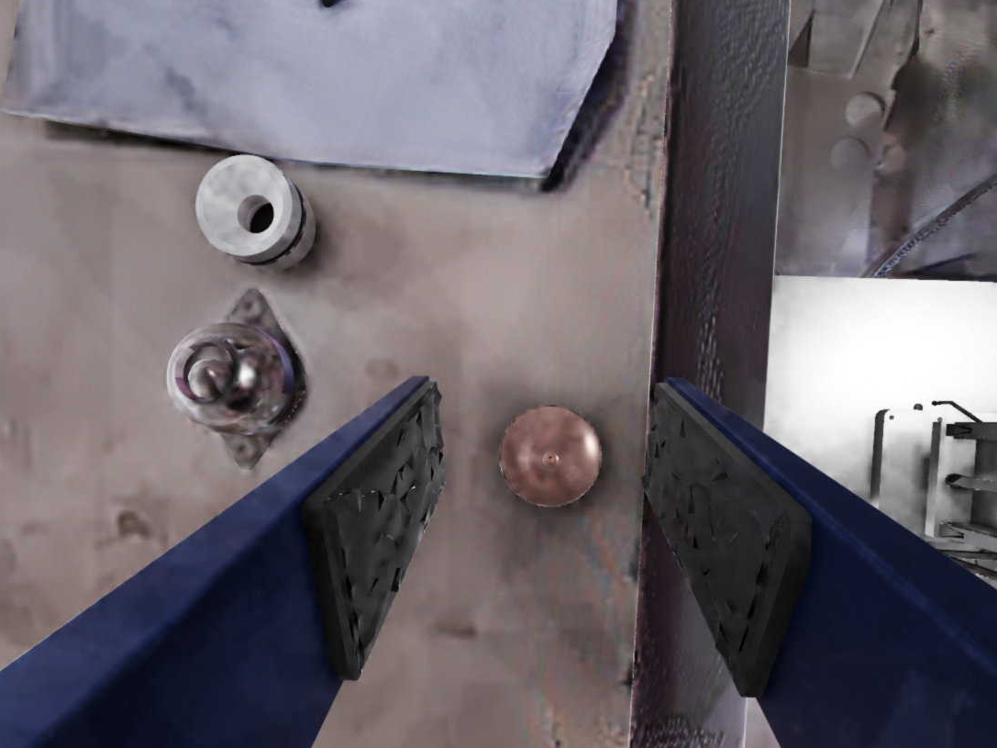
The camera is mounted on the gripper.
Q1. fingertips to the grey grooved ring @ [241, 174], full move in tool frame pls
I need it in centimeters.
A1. left 7.6, then up 5.7, then forward 3.0

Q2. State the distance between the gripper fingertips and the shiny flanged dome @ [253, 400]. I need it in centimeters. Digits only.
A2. 7.5

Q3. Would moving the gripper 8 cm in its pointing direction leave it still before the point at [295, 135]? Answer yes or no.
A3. No

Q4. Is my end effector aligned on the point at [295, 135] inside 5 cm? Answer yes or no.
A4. No

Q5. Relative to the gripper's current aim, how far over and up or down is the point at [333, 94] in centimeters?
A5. left 5.8, then up 7.9

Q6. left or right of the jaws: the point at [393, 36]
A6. left

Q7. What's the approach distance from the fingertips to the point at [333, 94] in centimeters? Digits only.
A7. 4.9

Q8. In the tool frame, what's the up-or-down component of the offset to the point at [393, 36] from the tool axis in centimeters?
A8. up 9.3

